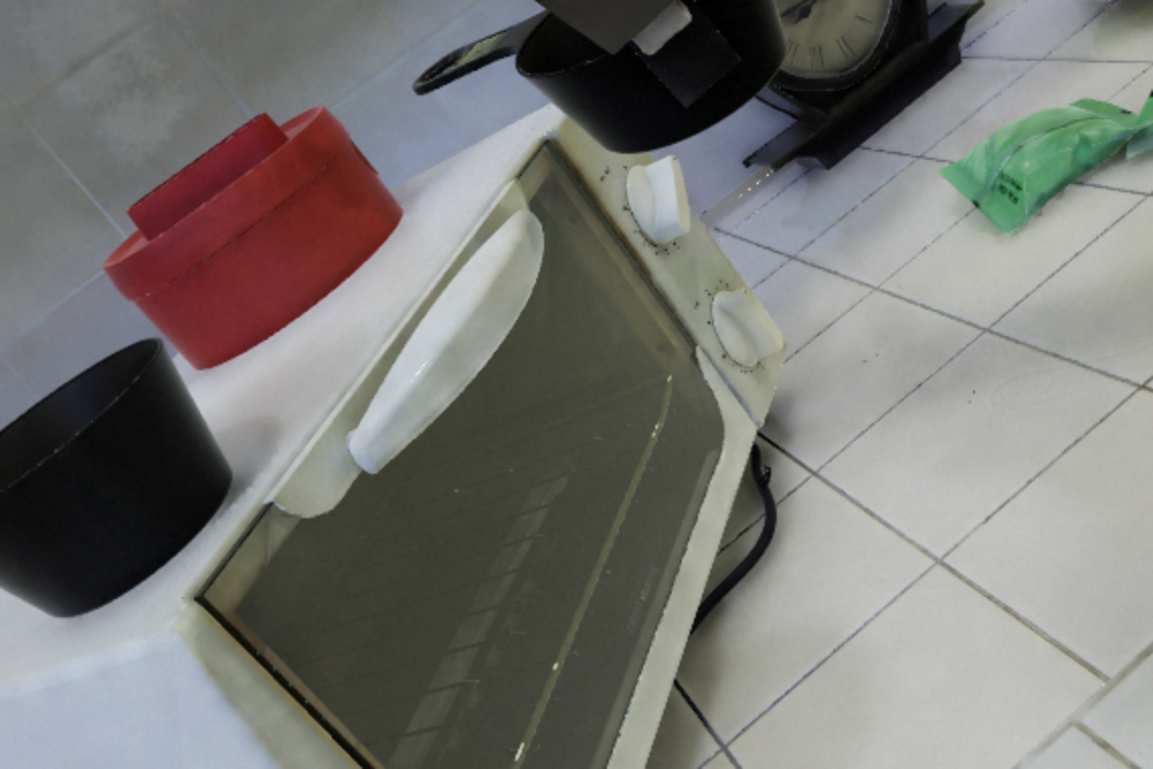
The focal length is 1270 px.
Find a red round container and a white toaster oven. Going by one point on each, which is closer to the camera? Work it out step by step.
Red round container: at (233, 276), depth ~ 52.3 cm
White toaster oven: at (371, 725), depth ~ 36.8 cm
Compare the depths: 36.8 < 52.3
Closer: white toaster oven
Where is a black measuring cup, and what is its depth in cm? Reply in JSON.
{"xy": [55, 468], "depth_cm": 34.0}
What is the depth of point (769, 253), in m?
0.854
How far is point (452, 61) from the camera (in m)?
0.491
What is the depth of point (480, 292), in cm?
42.4
